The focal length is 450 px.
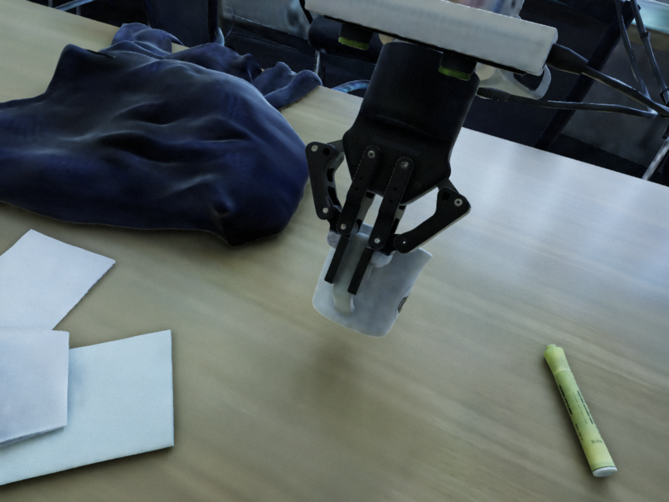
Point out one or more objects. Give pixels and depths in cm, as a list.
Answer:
- dark navy jacket (176,114): 61.5 cm
- paper towel (136,372): 40.7 cm
- yellow cylinder (568,393): 41.4 cm

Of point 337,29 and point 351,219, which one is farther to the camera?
point 337,29

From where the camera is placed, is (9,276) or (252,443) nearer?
(252,443)

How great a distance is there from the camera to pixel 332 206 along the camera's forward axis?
1.115 ft

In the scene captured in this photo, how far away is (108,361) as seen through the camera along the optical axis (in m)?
0.412

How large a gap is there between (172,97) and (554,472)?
2.078 feet

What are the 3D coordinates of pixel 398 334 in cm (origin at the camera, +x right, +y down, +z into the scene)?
(6.6, 8.7, 46.3)

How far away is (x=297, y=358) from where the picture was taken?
0.437 metres

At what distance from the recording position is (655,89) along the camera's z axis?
1704 millimetres

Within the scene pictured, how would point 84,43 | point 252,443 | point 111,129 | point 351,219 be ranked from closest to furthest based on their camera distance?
1. point 351,219
2. point 252,443
3. point 111,129
4. point 84,43

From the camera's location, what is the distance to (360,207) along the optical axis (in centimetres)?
33.1

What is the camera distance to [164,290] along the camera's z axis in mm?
482

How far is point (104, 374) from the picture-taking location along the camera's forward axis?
15.88 inches

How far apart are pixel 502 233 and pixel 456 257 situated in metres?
0.085

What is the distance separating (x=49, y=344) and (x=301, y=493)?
0.256m

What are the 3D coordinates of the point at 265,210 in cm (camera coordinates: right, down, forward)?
(-8.1, -4.7, 52.3)

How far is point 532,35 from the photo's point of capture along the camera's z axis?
21.1 centimetres

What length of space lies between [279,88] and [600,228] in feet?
1.851
